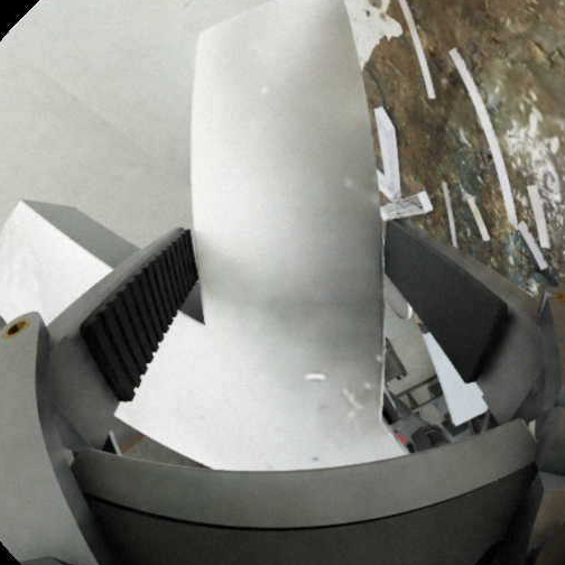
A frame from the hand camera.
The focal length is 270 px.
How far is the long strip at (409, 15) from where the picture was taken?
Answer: Approx. 8 inches.
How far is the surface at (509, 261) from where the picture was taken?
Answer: Approx. 12 inches.
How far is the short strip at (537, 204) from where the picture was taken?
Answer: Approx. 8 inches.
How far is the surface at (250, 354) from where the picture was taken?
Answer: Approx. 4 inches.
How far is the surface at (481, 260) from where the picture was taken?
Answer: Approx. 15 inches.
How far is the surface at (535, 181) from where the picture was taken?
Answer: Approx. 8 inches.
